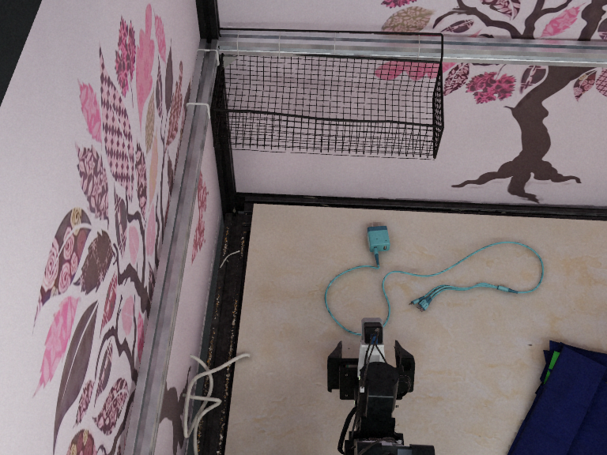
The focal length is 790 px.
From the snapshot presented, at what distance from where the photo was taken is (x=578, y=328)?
1.477 meters

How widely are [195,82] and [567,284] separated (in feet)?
2.656

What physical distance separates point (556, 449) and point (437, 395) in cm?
21.1

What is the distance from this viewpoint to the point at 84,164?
2.368ft

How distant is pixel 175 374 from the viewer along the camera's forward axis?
49.77 inches

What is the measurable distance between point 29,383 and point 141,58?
43.5cm

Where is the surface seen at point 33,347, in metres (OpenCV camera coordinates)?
(-0.214, 0.096, 0.618)

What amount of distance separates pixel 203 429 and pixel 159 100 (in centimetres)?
64.5

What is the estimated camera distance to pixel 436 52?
129.4 centimetres

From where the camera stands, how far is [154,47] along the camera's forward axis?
0.972 metres

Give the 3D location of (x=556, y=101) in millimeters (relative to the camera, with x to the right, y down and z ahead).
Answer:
(454, -227, 1440)

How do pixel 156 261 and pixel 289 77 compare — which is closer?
pixel 156 261

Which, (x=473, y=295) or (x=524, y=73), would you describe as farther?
(x=473, y=295)

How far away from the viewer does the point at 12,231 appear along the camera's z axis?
561 mm

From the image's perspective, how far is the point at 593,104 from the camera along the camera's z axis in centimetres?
144.3

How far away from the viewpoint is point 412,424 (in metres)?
1.367
